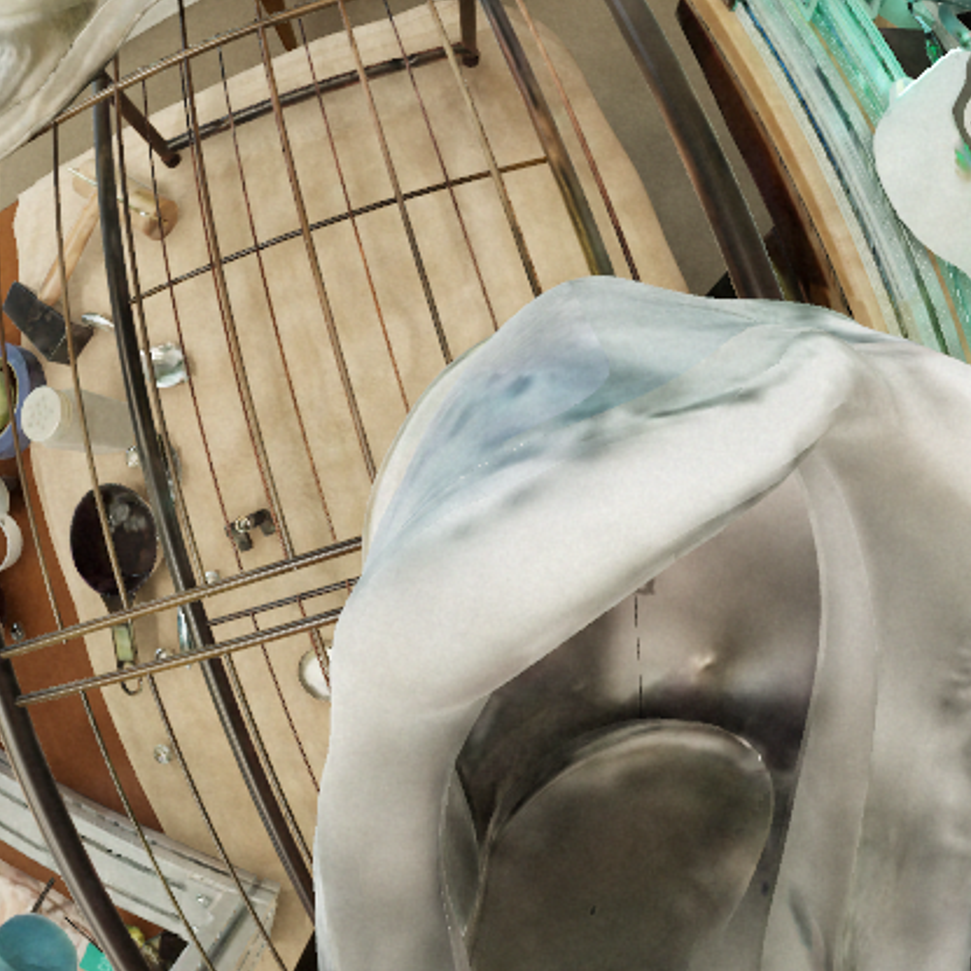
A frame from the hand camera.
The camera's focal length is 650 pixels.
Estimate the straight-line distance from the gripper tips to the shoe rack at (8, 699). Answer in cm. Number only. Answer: 21.4
